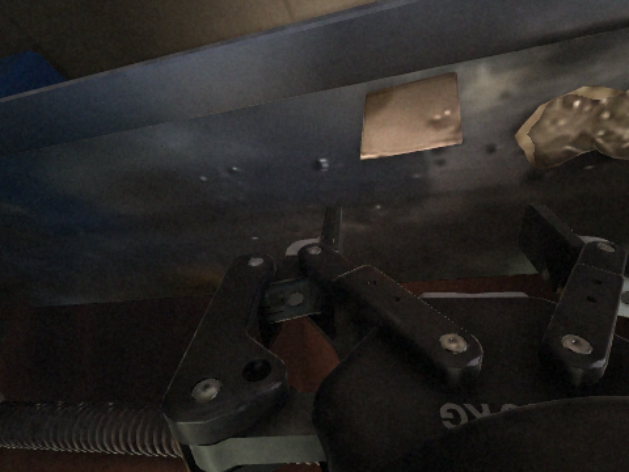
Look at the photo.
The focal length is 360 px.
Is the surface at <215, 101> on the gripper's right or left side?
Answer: left
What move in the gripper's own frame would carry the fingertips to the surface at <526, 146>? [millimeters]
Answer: 76 to the right, 13 up, 80 forward
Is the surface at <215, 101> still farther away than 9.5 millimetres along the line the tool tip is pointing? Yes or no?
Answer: yes
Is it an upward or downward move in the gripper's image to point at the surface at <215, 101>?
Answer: up
